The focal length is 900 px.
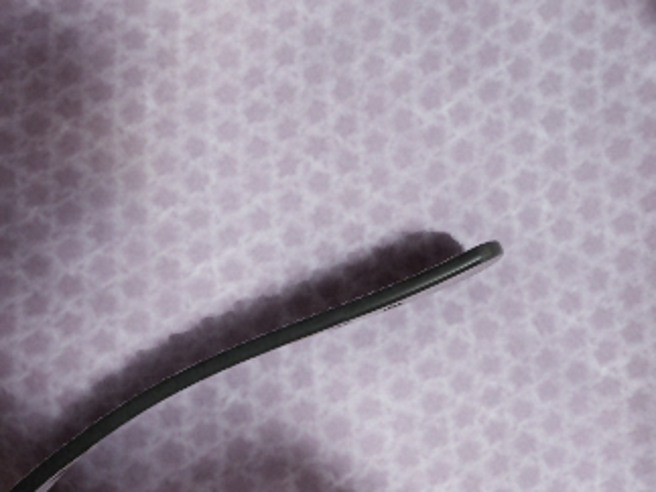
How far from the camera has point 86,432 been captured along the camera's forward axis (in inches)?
4.63

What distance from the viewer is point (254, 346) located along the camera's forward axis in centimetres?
11.7

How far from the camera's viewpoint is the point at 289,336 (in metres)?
0.116

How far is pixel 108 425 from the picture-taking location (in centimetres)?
11.7
